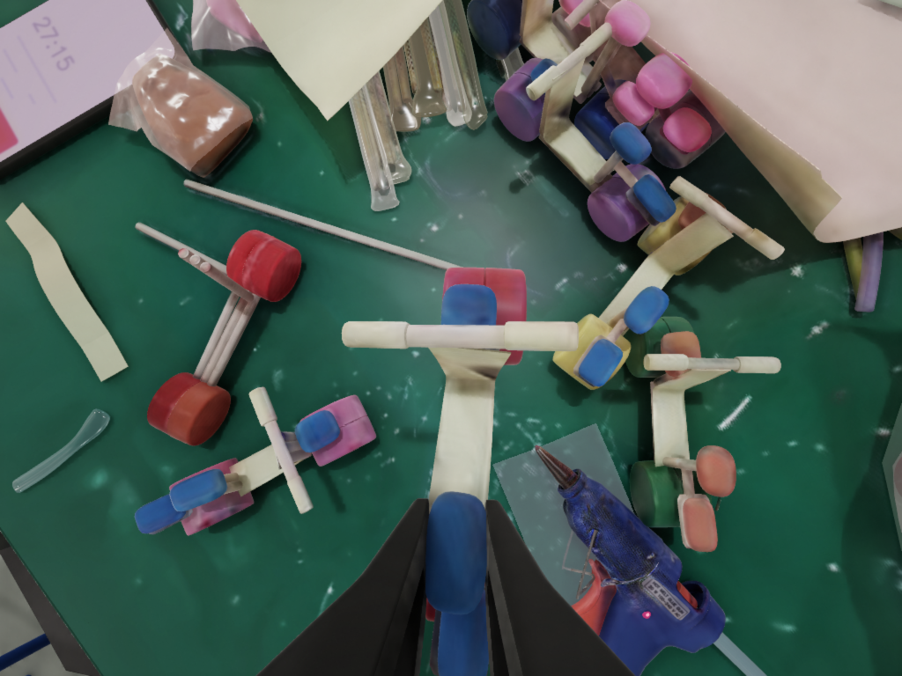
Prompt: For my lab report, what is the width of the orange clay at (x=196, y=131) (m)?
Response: Approx. 0.05m

